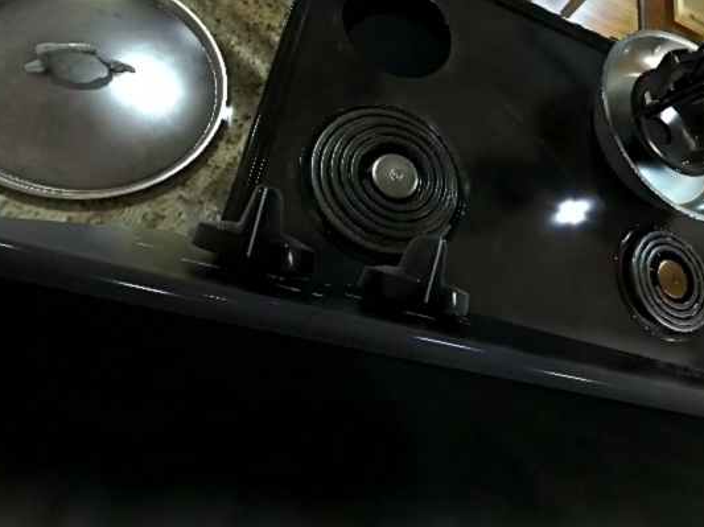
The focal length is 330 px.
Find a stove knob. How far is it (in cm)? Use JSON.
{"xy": [420, 264], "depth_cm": 13.6}
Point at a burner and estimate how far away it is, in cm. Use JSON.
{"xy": [399, 180], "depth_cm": 38.9}
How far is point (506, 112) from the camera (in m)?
0.487
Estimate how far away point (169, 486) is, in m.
0.066
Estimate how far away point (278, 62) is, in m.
0.400
